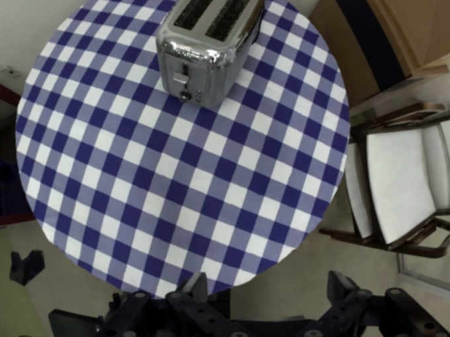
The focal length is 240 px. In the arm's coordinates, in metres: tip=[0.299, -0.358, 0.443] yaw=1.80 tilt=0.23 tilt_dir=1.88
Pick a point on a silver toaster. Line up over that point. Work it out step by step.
Silver toaster: at (223, 9)
Spot straight below the gripper: (225, 220)
Error right in the image ~ -0.031 m
Error up in the image ~ 0.390 m
Image right, in the arm's axes = (cos(yaw), sin(yaw)) = (cos(1.80), sin(1.80)) = (-0.227, 0.974)
Image up, in the arm's axes = (-sin(yaw), cos(yaw)) = (-0.974, -0.227)
Move = error right * image right + error up * image up = -0.031 * (-0.227, 0.974) + 0.390 * (-0.974, -0.227) = (-0.373, -0.119) m
New position = tip + move = (0.299, -0.358) + (-0.373, -0.119) = (-0.074, -0.477) m
Length of the move = sqrt((-0.373)**2 + (-0.119)**2) = 0.392 m
Lined up already (within 0.02 m)? 0.392 >= 0.02, so no
